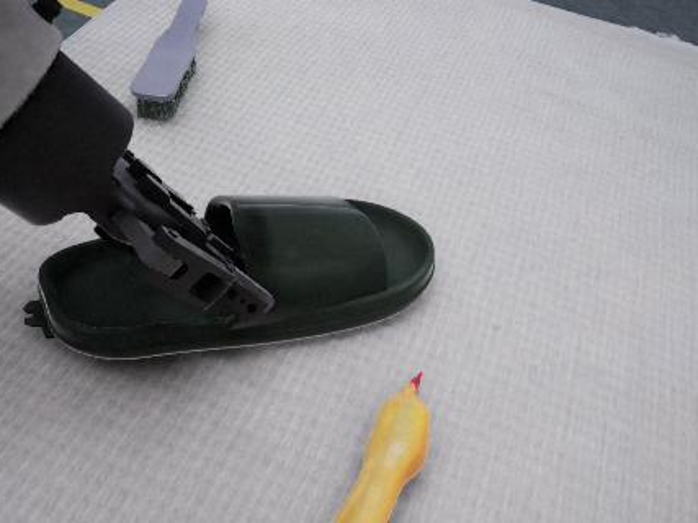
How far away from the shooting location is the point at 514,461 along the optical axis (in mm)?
409

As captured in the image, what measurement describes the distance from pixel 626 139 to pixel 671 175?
0.060 m

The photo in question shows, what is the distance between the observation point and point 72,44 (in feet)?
2.142

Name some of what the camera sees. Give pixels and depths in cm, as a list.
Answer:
- yellow rubber chicken (406,412): 38.3 cm
- grey brush (177,54): 61.2 cm

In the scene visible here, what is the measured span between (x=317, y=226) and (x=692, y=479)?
0.293 metres

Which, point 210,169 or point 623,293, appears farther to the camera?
point 210,169

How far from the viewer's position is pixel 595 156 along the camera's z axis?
0.632 m

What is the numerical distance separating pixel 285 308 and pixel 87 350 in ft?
0.412

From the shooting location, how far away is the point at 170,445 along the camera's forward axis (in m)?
0.394

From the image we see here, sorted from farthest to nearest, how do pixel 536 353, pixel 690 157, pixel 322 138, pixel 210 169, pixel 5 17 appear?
pixel 690 157
pixel 322 138
pixel 210 169
pixel 536 353
pixel 5 17

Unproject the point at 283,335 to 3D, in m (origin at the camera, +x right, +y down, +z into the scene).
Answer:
(-0.044, 0.050, 0.439)

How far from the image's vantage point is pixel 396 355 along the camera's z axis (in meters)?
0.454

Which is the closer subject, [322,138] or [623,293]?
[623,293]

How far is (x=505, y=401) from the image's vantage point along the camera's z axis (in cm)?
43.8

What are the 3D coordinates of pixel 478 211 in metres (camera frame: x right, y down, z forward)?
(0.112, -0.043, 0.561)

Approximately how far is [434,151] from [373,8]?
10.36 inches

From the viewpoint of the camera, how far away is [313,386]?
43.1 centimetres

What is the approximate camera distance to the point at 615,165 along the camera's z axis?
625mm
